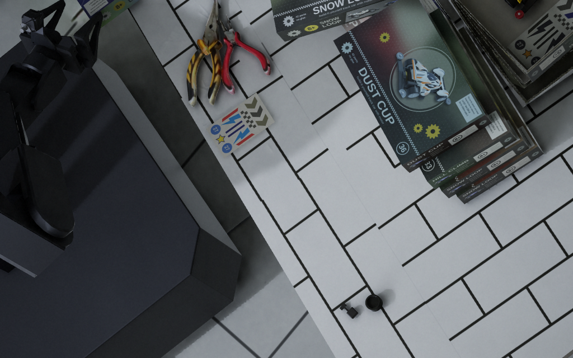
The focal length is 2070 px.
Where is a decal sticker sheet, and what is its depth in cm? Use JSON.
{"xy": [255, 115], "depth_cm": 324.1}
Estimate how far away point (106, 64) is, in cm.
415.1
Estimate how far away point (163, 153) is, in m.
3.900
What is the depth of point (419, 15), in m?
3.016
